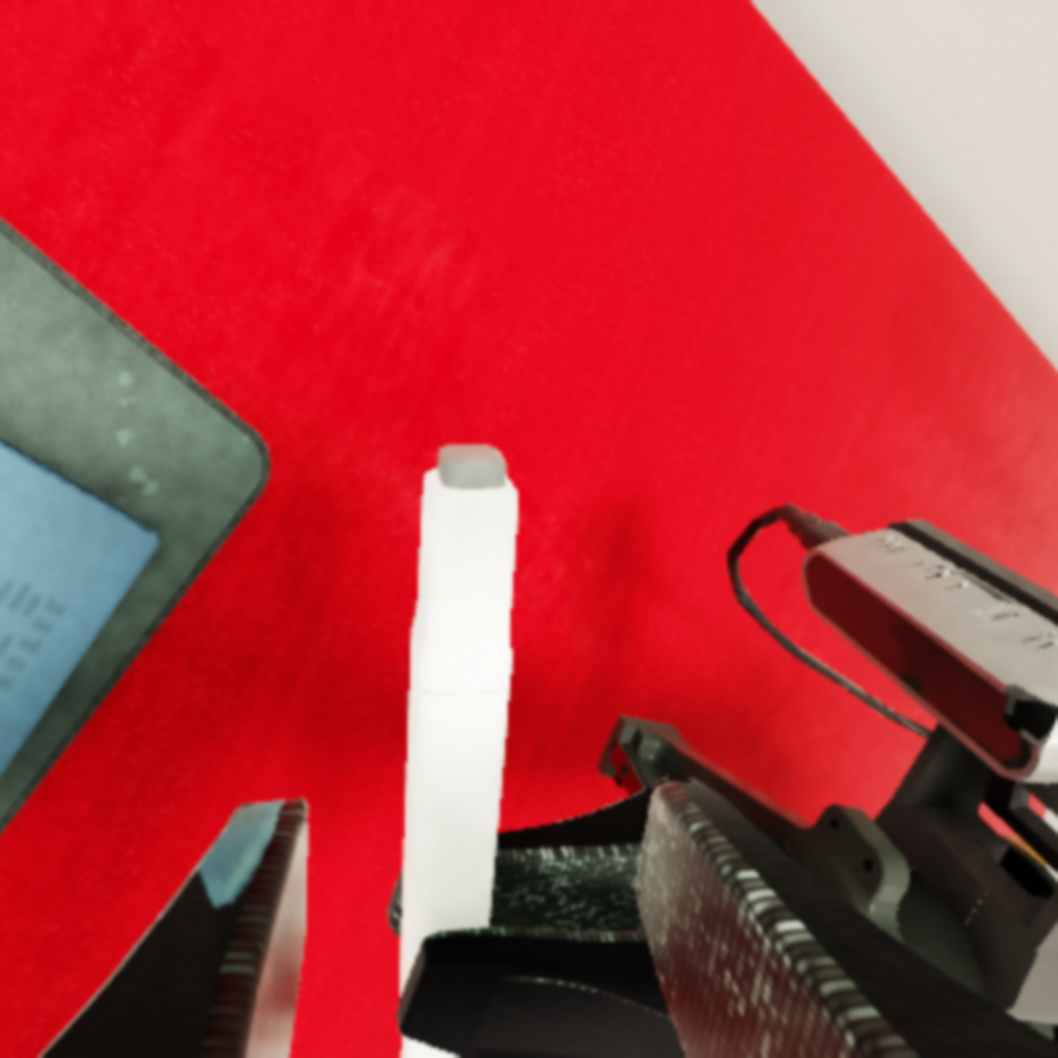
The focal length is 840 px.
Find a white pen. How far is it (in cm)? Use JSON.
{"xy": [461, 784], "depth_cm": 14.4}
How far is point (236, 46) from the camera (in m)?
0.25
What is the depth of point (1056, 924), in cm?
16.0
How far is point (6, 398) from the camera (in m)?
0.23
